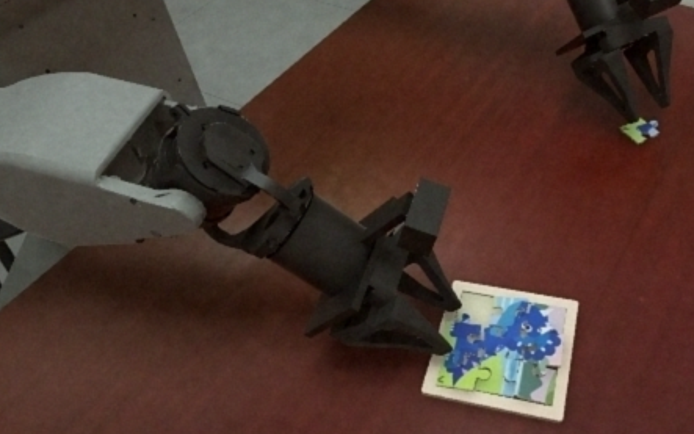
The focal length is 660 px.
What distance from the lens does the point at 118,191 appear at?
0.43 meters

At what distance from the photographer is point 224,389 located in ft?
1.77

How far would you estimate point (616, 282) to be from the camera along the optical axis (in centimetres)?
54.0

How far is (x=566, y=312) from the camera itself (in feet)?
1.72

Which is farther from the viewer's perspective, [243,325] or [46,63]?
[46,63]

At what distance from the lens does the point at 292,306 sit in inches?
23.00

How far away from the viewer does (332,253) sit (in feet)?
1.50

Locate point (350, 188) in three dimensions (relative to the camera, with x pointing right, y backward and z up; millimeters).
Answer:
(5, -671, 29)

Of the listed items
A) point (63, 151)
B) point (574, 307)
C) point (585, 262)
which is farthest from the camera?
point (585, 262)

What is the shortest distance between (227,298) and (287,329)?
0.07m

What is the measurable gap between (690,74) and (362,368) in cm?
51.1

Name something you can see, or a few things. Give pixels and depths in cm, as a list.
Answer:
- cream puzzle board [481, 303]: 54.7 cm

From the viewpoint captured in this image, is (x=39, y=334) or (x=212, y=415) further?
(x=39, y=334)

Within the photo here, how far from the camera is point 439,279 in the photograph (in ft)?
1.66

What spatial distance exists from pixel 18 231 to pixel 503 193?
85.3cm

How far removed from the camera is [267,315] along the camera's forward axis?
58.2 centimetres

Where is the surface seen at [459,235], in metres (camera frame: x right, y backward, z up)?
(0.107, -0.605, -0.018)

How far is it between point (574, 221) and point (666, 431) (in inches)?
8.25
